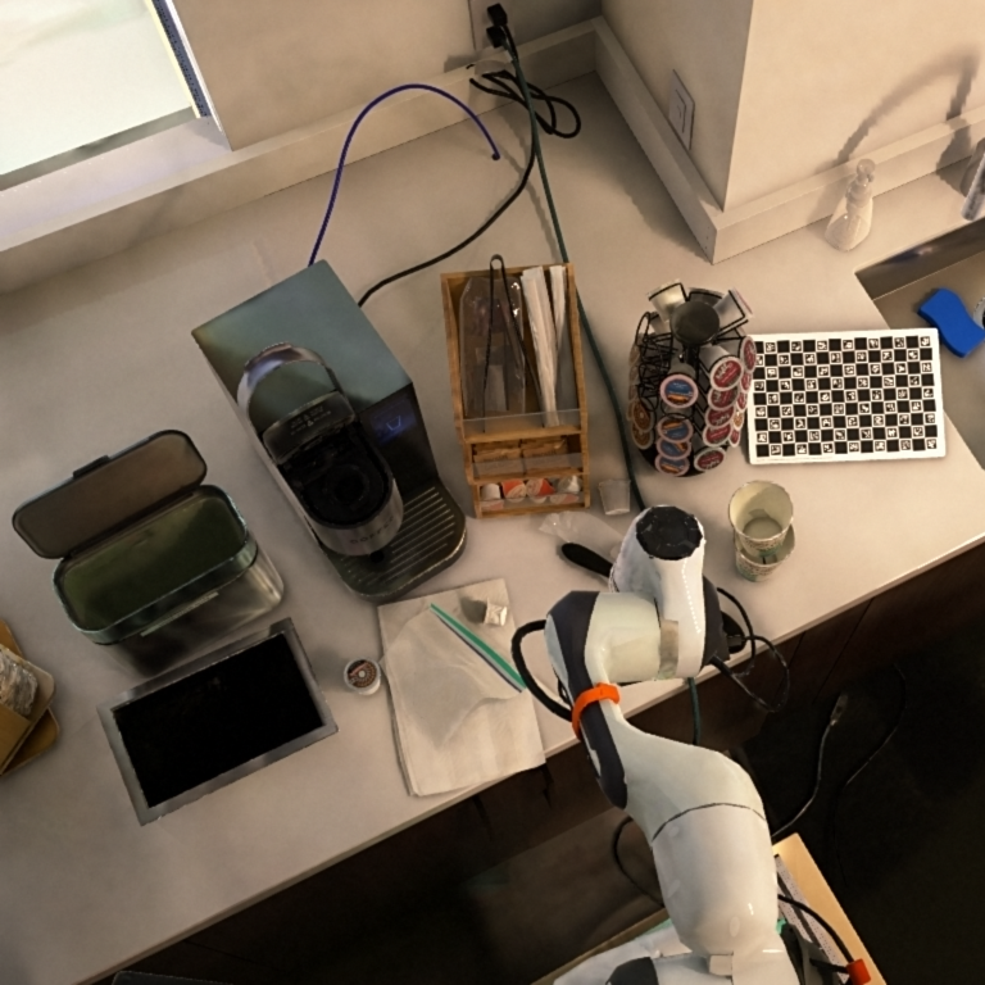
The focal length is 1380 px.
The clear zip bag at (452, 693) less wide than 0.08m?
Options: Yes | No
No
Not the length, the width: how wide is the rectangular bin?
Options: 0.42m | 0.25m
0.25m
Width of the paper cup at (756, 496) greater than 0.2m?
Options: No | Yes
No
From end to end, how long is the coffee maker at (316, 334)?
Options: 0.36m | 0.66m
0.36m
